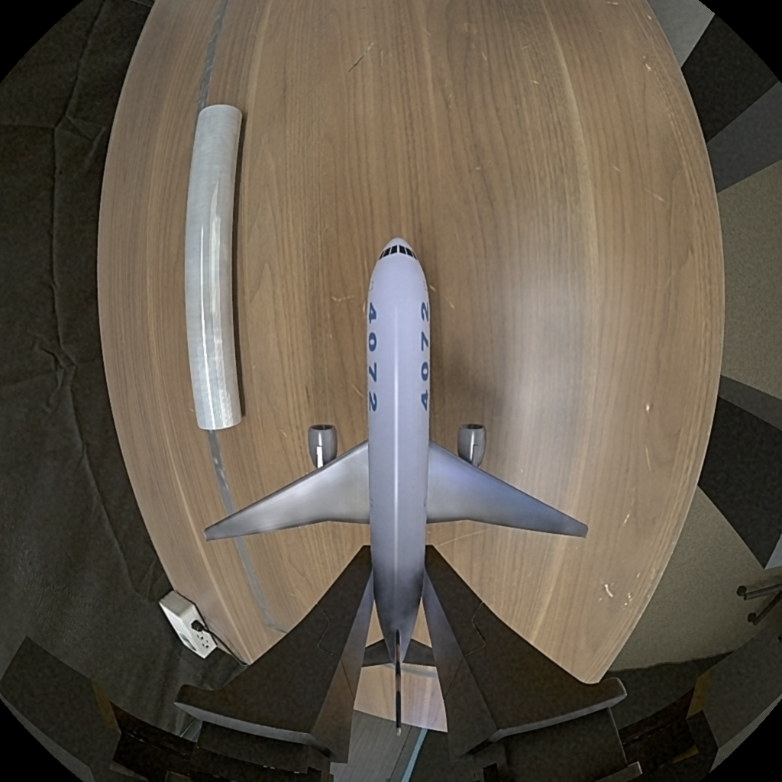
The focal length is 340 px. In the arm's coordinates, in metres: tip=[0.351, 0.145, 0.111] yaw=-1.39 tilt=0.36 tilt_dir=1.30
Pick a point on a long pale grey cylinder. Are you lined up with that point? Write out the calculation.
Long pale grey cylinder: pixel (237, 324)
Going straight down, the gripper lands at: (461, 421)
Gap right in the image ≈ -0.205 m
Gap up in the image ≈ 0.071 m
Image right, in the arm's axes = (cos(yaw), sin(yaw)) = (cos(-1.39), sin(-1.39)) = (0.180, -0.984)
Image up, in the arm's axes = (-sin(yaw), cos(yaw)) = (0.984, 0.180)
Move = gap right × image right + gap up × image up = -0.205 × (0.180, -0.984) + 0.071 × (0.984, 0.180) = (0.033, 0.214) m
New position = tip + move = (0.351, 0.145) + (0.033, 0.214) = (0.384, 0.359) m
Length of the move = √(0.033² + 0.214²) = 0.217 m
Lined up (within 0.02 m)? 0.217 ≥ 0.02, so no
